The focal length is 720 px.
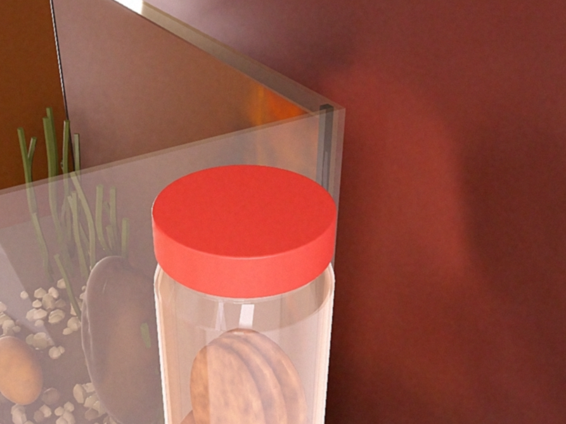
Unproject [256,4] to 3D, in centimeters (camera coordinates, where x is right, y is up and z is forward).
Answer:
(-1.9, 15.1, 52.5)

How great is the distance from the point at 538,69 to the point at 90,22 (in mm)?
512

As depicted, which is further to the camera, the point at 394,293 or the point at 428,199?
the point at 394,293

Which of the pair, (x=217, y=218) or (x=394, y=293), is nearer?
(x=217, y=218)

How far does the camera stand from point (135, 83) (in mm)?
669

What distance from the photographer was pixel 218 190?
13.91 inches

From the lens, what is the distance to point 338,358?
56.6 centimetres

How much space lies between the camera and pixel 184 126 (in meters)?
0.61

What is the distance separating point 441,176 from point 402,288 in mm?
94

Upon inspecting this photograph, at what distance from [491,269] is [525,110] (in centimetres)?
9.5

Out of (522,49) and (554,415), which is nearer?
(522,49)

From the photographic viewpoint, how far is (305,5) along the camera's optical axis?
0.48 meters

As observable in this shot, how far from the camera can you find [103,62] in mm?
724

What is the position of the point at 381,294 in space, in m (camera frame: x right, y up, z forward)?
(0.067, -0.057, 0.494)

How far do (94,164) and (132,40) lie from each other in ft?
0.77

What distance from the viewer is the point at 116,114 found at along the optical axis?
735 millimetres

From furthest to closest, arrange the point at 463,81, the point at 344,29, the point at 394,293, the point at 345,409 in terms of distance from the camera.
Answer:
the point at 345,409 > the point at 394,293 > the point at 344,29 > the point at 463,81

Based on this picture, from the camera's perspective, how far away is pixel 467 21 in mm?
366

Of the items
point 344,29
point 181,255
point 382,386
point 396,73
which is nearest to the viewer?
point 181,255

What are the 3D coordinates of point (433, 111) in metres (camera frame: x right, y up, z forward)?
(0.084, 0.056, 0.404)

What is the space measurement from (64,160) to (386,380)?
416 mm

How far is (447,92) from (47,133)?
46.1 cm

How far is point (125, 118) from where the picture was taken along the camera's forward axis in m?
0.72
